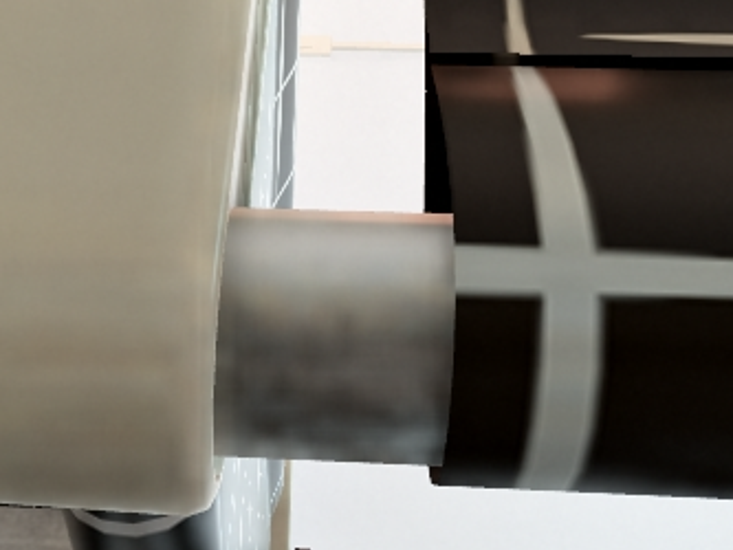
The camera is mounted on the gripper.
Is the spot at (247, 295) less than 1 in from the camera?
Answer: No
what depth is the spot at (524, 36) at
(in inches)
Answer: 2.8 in
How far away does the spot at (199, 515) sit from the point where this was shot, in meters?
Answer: 0.103 m
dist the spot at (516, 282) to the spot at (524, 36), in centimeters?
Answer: 2.2 cm
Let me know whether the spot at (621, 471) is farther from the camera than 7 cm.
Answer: No
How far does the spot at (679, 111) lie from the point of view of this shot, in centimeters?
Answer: 6.3 cm
